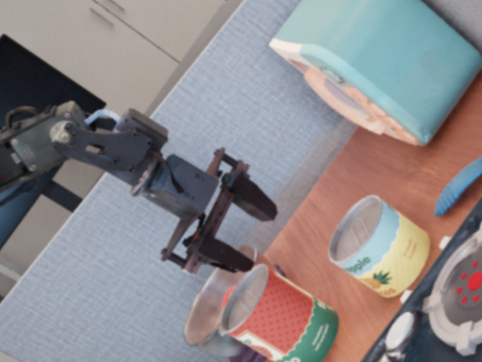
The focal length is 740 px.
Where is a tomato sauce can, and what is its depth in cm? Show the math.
Position in the image: (279, 317)
Endpoints: (231, 293), (331, 346)
Apparent size = sqrt((331 - 231)**2 + (346 - 293)**2) = 113 px
True size ~ 10.4 cm
Depth = focal length * true size / apparent size = 740 * 10.4 / 113 = 68.1 cm
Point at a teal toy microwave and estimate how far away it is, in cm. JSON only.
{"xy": [404, 96], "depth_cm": 68.2}
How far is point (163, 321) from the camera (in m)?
0.999
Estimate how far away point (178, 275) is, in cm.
98.0
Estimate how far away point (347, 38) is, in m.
0.663
